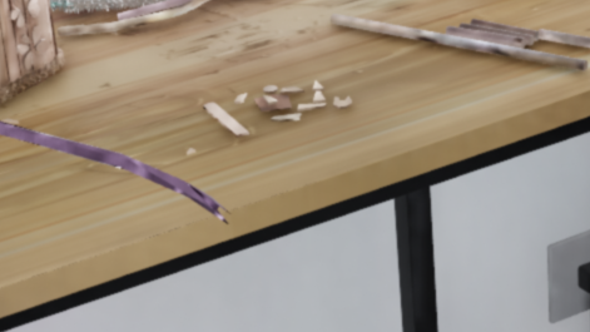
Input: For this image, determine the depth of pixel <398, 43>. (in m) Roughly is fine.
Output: 1.3m
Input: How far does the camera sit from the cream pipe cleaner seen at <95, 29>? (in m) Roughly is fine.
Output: 1.4m
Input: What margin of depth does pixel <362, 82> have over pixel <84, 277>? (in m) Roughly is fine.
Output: 0.2m
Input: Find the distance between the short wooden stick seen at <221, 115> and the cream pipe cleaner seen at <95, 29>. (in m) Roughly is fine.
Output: 0.2m
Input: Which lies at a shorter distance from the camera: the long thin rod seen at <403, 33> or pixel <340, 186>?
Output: Pixel <340, 186>
